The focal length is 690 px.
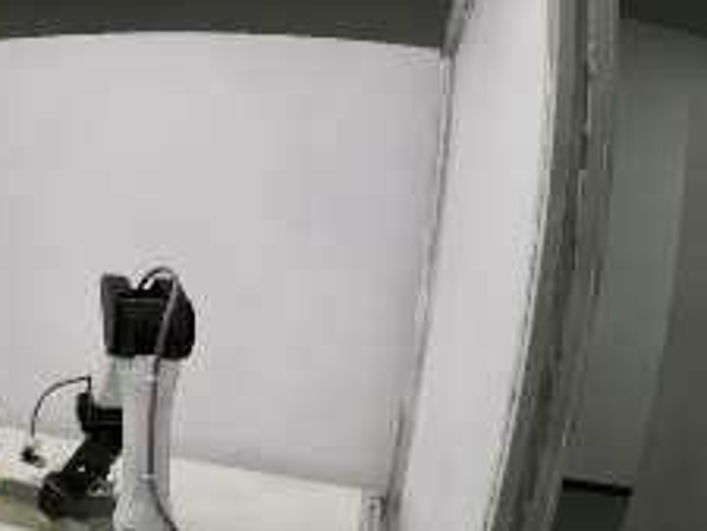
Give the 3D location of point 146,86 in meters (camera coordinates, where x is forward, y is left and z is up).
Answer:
(1.464, 0.446, 0.414)

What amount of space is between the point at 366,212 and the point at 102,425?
29.43 inches

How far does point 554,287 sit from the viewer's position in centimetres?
36.6

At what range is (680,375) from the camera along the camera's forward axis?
1.32m

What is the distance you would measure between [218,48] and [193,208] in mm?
366

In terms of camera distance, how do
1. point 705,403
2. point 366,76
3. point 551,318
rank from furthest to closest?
point 366,76, point 705,403, point 551,318

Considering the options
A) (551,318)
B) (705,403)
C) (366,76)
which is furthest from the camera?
(366,76)

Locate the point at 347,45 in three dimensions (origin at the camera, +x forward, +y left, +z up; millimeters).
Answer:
(1446, 0, 477)

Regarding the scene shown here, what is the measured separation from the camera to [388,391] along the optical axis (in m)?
1.45

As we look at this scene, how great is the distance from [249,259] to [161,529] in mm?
843

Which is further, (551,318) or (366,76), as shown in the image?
(366,76)

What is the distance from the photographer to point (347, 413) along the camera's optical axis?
4.781ft

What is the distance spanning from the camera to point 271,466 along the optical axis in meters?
1.47

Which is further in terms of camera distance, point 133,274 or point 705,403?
point 133,274

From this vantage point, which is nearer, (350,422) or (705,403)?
(705,403)

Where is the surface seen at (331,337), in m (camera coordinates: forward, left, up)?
(1.456, 0.047, -0.154)

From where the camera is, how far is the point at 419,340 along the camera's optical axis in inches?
56.22

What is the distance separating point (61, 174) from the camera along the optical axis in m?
1.47

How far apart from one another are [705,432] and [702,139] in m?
0.60

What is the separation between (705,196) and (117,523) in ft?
4.12

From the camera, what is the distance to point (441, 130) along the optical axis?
142.1 cm

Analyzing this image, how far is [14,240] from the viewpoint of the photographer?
148.1cm

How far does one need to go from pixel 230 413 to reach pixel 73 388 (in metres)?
0.38
